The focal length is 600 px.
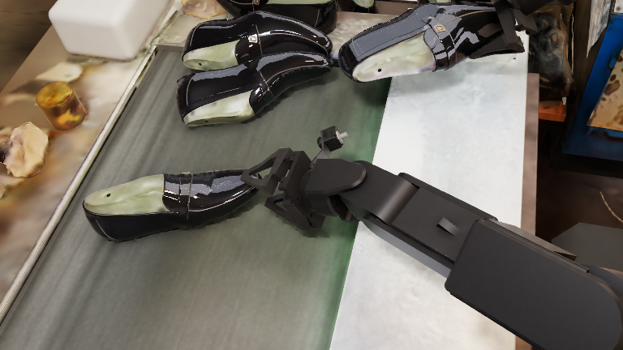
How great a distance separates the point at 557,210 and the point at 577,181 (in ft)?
0.41

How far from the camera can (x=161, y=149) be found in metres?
1.03

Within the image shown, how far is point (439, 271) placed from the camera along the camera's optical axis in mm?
681

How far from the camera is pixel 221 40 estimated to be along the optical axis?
1.06 metres

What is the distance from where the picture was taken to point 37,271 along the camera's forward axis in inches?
35.52

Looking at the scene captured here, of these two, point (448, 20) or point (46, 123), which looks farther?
point (46, 123)

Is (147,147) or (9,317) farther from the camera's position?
(147,147)

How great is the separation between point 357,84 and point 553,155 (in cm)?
92.5

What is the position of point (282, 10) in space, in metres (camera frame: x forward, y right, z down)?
(1.122, -0.054, -0.307)

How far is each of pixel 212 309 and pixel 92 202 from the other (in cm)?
23.6

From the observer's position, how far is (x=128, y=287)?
872 mm

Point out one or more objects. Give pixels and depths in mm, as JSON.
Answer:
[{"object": "black shoe", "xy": [209, 193], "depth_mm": 893}, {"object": "beige rag", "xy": [30, 162], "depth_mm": 1006}]

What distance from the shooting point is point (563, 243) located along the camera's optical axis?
136.9 centimetres

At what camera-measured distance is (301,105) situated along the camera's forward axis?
1061 mm

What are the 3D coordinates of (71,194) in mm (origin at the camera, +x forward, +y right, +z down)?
(975, -388, 32)

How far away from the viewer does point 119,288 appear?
87.2cm

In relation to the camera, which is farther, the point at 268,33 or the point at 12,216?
the point at 268,33

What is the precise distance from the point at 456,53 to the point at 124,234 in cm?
57.5
